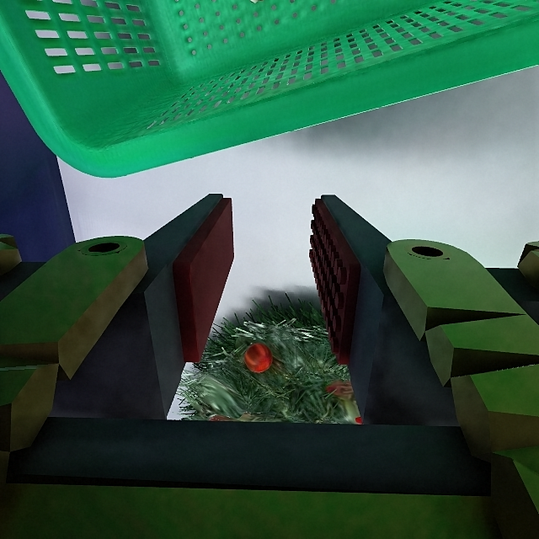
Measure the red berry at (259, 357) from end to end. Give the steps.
Physical span ≈ 2.3 cm
Endpoints: (244, 357), (272, 357)
Span in pixels = 272 - 244 = 28 px
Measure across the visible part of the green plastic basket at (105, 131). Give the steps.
Physical span ≈ 18.9 cm
Endpoints: (11, 89), (450, 89)
Span in pixels = 450 - 11 = 439 px
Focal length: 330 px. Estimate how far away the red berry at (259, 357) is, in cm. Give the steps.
Distance = focal length × physical span / span in pixels = 330 × 2.3 / 28 = 27.1 cm
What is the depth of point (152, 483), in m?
0.02
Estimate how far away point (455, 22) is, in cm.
13.5
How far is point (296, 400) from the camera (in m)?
0.30
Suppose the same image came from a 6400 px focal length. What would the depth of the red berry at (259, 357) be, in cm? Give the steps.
Distance = focal length × physical span / span in pixels = 6400 × 2.3 / 28 = 525.7 cm
